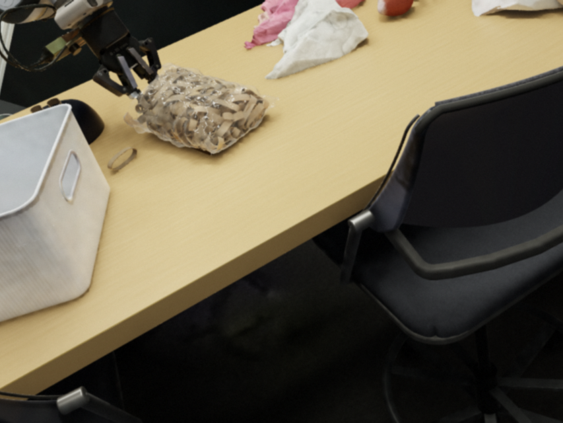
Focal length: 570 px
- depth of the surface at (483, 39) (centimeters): 102.5
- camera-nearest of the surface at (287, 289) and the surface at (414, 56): surface at (414, 56)
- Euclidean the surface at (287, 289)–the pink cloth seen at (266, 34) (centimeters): 105.2
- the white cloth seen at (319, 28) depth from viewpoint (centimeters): 114.0
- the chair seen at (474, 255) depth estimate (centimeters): 93.3
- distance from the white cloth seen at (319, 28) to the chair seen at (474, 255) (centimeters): 54.6
